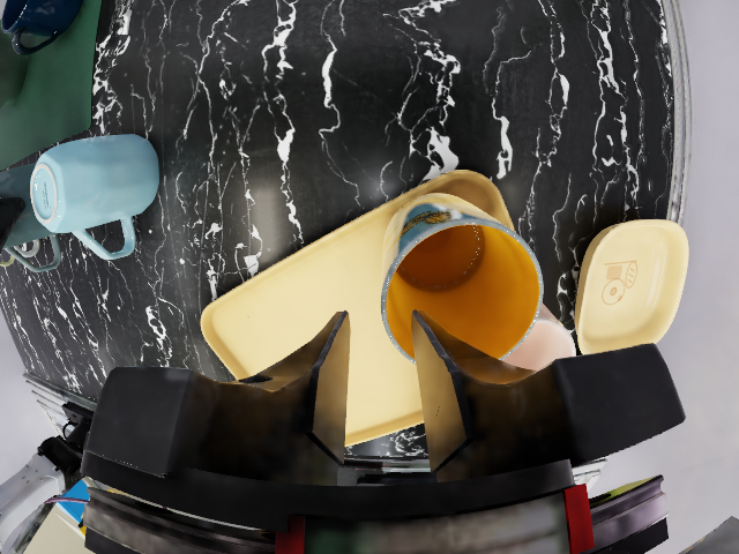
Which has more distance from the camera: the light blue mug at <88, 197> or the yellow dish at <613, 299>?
the yellow dish

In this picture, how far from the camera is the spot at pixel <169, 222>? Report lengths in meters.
0.270 meters

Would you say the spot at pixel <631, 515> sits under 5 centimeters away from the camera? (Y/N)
Y

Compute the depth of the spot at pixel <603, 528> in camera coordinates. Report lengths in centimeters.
2.2 centimeters

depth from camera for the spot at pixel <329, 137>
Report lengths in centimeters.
23.7 centimeters

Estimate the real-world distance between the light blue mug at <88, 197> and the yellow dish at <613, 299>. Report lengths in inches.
19.0 inches

